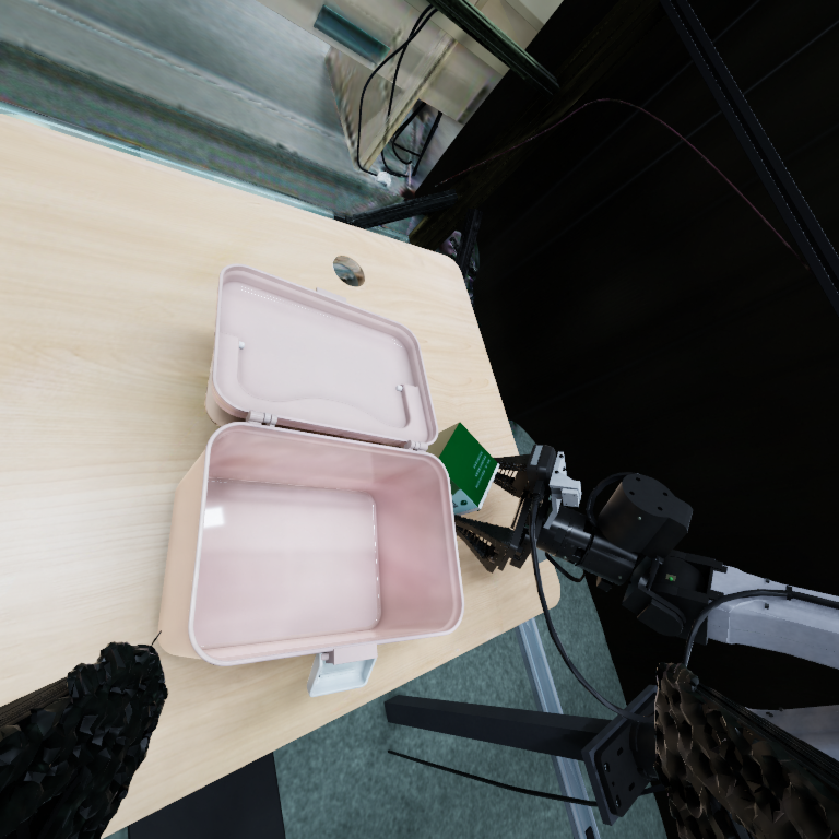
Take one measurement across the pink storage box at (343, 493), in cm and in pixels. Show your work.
Physical span: about 22.5 cm
Edges: (194, 463), (454, 516)
Apparent span = sqrt((454 - 194)^2 + (516 - 463)^2) = 265 px
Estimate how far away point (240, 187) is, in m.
1.332
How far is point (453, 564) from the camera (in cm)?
40.0
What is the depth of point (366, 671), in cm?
33.2
